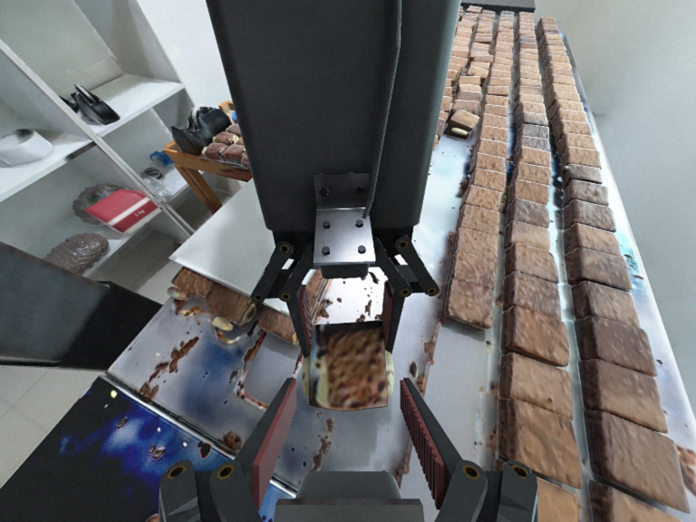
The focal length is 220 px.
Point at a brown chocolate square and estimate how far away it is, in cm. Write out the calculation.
Location: (353, 372)
Opposite edges: (301, 370), (393, 363)
Apparent size = √((393 − 301)² + (370 − 363)²) = 92 px
Physical size ≈ 8.2 cm
Depth = focal length × physical size / apparent size = 220 × 8.2 / 92 = 19.6 cm
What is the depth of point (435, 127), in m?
0.100
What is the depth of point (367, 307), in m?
0.311
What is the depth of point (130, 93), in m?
0.985
